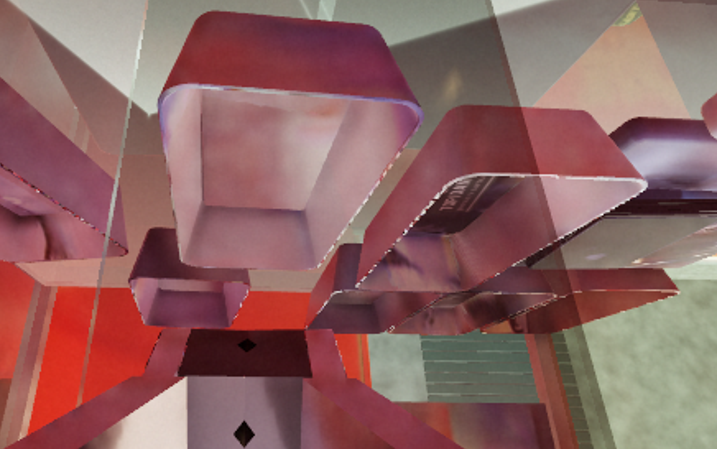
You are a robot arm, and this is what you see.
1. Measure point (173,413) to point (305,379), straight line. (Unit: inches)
0.7 in
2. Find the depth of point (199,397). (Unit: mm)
68 mm
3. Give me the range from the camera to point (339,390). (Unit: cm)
6.8 cm
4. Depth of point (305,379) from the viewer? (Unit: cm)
7.0 cm
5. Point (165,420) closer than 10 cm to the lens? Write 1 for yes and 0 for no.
1
